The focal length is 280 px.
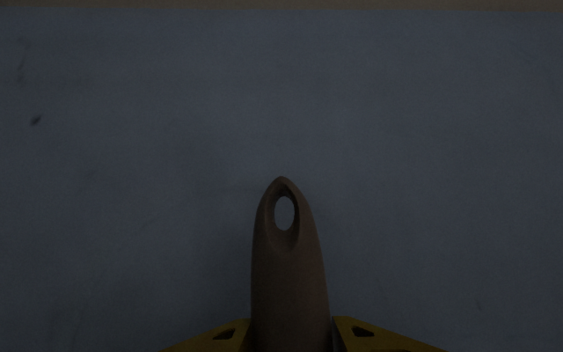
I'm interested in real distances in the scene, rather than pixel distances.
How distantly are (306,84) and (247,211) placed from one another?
8.9 centimetres

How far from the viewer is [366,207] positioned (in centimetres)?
14.9

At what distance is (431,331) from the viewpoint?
130 mm

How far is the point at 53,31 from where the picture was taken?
19.2cm

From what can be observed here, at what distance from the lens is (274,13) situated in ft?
0.645

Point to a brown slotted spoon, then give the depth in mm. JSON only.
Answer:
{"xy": [286, 324], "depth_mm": 75}

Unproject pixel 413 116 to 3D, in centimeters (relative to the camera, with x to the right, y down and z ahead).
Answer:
(8.0, -3.6, 16.8)

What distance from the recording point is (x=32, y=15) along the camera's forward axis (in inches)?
7.77

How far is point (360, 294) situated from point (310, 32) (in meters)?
0.168

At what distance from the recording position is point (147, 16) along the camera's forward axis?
0.196 meters

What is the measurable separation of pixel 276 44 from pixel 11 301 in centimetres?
20.4

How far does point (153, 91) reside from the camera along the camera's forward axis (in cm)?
17.5

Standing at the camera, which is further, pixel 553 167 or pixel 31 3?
pixel 31 3

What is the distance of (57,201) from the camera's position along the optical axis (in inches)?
5.97

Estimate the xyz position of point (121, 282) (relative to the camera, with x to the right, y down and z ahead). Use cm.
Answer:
(-7.9, 5.3, 13.7)

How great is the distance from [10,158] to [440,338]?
0.815 ft

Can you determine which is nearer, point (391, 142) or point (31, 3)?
point (391, 142)

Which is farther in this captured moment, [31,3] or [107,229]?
[31,3]
